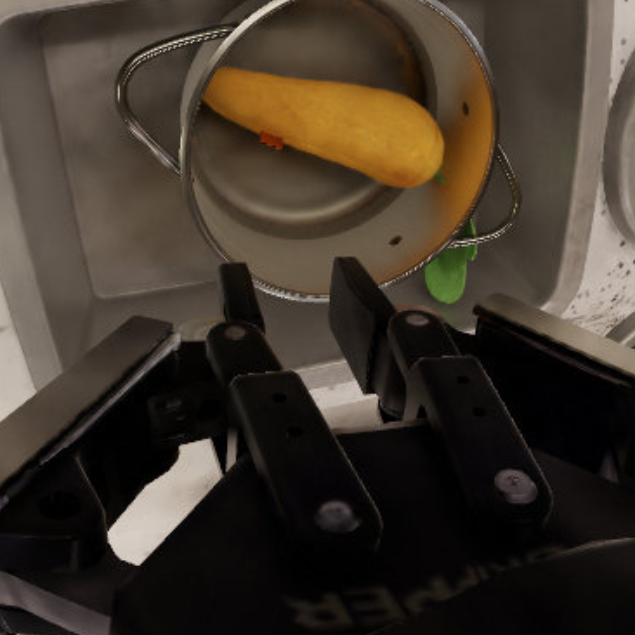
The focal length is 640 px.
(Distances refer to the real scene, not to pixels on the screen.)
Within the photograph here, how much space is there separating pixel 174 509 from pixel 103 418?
226mm

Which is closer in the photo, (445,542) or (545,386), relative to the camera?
(445,542)

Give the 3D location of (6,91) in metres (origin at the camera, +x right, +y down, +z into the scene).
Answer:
(-0.104, -0.074, 0.186)

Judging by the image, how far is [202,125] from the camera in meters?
0.267

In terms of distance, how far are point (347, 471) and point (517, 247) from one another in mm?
254

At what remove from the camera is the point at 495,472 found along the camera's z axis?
0.088 meters

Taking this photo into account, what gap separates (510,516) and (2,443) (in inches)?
2.80

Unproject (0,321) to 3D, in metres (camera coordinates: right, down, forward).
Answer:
(-0.120, 0.005, 0.223)

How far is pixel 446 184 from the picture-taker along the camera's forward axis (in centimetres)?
27.6

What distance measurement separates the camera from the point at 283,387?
105 millimetres

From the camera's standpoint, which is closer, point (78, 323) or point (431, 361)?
point (431, 361)

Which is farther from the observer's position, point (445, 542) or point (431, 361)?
point (431, 361)

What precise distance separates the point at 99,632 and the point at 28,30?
0.218 m

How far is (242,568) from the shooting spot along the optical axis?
0.257 ft

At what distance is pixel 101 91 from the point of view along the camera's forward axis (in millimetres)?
246

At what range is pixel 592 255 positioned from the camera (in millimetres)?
294

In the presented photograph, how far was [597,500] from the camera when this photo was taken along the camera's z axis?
0.091 m
